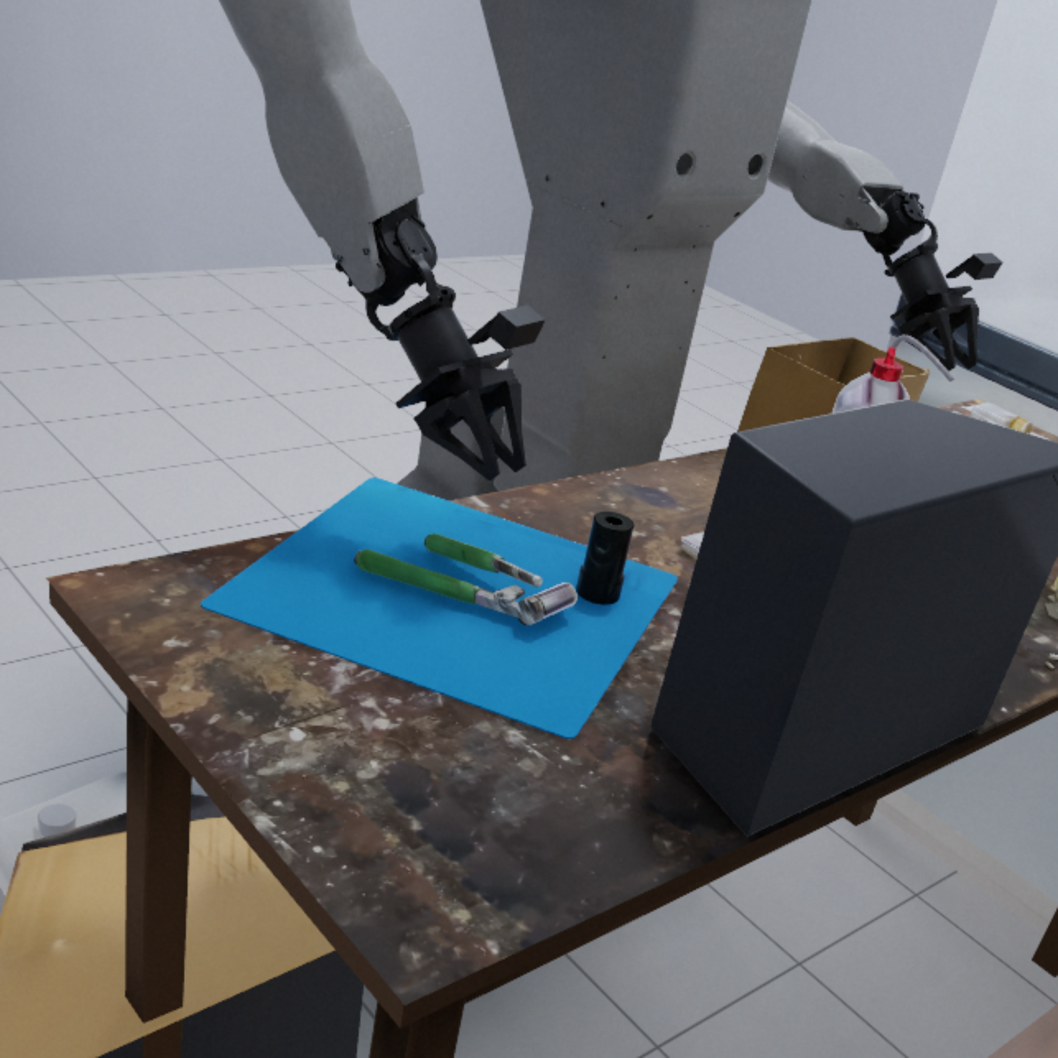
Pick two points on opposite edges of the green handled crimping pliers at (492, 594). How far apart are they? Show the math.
Physical span ≈ 17.4 cm
Opposite edges: (383, 576), (567, 607)
Span in the image = sqrt((567 - 383)^2 + (607 - 576)^2) = 187 px
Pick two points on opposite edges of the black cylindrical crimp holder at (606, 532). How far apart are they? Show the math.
Physical span ≈ 8.9 cm
Opposite edges: (596, 603), (614, 512)
Span in the image = sqrt((614 - 596)^2 + (603 - 512)^2) = 93 px
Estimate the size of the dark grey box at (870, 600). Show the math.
Physical span ≈ 33.5 cm
Opposite edges: (812, 806), (927, 405)
Span in the image = sqrt((927 - 812)^2 + (806 - 405)^2) = 417 px
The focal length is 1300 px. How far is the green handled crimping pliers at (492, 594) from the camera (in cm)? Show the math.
Distance = focal length * physical span / span in the image = 1300 * 17.4 / 187 = 121.0 cm
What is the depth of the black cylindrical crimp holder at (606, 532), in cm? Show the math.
Distance = focal length * physical span / span in the image = 1300 * 8.9 / 93 = 124.4 cm
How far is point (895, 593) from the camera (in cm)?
93.1
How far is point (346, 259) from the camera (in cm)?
114.5
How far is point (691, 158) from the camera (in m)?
1.46
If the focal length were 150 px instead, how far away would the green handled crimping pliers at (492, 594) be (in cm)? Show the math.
Distance = focal length * physical span / span in the image = 150 * 17.4 / 187 = 14.0 cm
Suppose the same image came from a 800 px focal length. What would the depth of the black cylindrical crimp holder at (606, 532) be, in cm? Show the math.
Distance = focal length * physical span / span in the image = 800 * 8.9 / 93 = 76.6 cm
